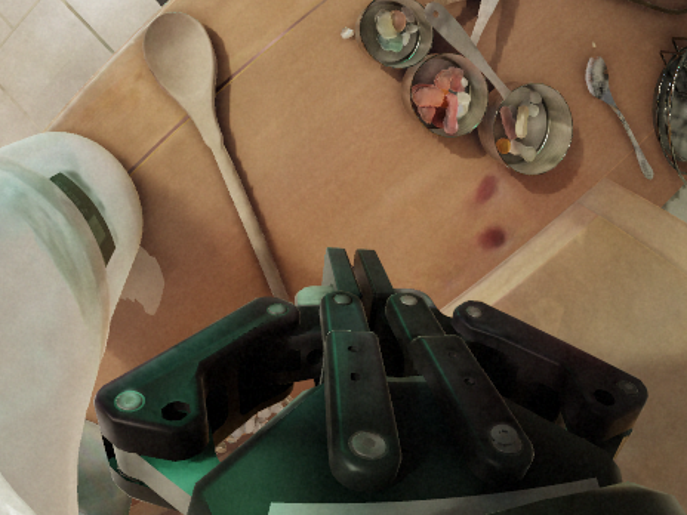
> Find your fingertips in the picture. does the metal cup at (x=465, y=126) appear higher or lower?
higher
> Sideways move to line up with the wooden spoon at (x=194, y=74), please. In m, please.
0.089 m to the left
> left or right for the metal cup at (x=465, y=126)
right
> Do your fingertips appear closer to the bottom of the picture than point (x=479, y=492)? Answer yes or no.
no
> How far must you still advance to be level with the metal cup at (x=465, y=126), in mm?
about 233 mm
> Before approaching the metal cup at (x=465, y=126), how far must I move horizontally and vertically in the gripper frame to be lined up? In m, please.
0.140 m to the right, 0.024 m up
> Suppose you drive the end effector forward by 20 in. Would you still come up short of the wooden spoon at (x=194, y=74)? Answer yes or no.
no
